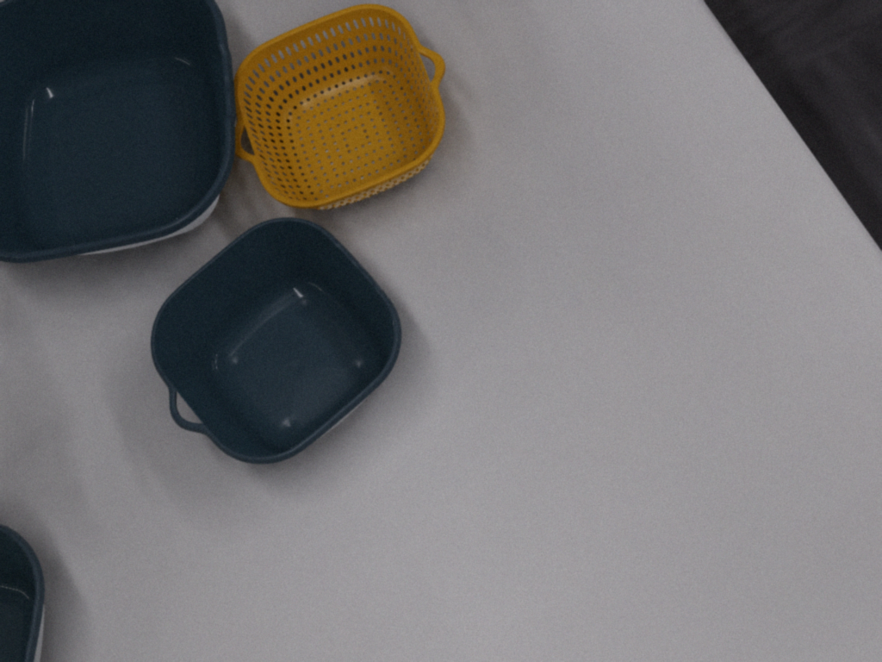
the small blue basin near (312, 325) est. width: 0.16m
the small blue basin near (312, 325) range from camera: 1.33m
